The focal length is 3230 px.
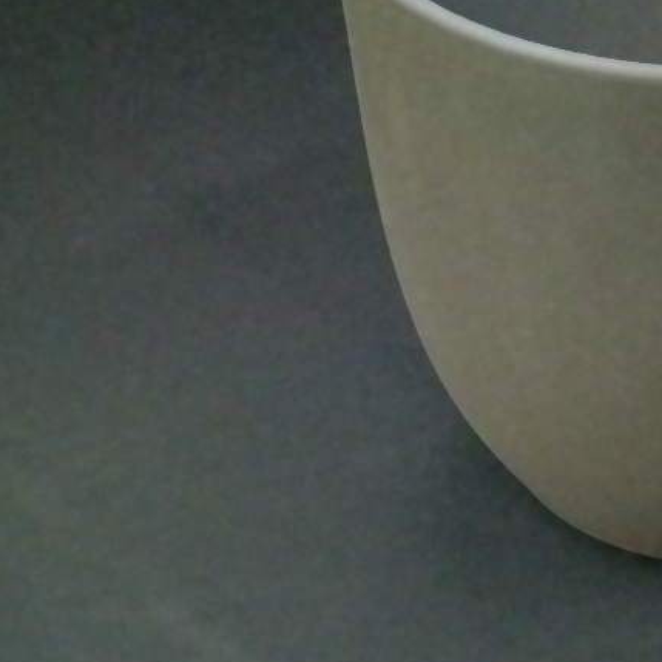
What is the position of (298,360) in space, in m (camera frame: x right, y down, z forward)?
(-0.006, 0.005, 0.587)

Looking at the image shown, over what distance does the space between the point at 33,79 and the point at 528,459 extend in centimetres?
19.2

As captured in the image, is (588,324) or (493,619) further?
(493,619)

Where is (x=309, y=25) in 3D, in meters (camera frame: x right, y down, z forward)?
(-0.005, -0.064, 0.680)

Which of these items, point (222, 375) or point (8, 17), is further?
point (8, 17)

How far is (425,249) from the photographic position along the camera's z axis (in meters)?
0.502

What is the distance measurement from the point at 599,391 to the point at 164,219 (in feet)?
0.508

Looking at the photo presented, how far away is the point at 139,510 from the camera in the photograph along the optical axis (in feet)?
1.823

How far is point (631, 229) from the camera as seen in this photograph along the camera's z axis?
1.536 feet

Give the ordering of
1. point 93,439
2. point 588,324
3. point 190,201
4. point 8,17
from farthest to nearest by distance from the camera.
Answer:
point 8,17 > point 190,201 > point 93,439 > point 588,324

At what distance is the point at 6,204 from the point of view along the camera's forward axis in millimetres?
634

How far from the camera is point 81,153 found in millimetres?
646

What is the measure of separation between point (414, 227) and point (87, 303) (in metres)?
0.120

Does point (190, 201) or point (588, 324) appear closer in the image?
point (588, 324)

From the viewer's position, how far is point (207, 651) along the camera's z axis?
52.6 centimetres

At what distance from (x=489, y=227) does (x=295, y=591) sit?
84 mm

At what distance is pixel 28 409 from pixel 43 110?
0.326ft

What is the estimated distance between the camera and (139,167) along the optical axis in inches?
25.24

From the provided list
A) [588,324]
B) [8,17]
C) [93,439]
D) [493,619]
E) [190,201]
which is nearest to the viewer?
[588,324]

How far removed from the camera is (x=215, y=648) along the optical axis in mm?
526

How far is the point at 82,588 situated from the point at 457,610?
0.207ft

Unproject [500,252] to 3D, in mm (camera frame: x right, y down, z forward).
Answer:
(25, -12, 485)

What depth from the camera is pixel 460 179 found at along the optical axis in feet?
1.581
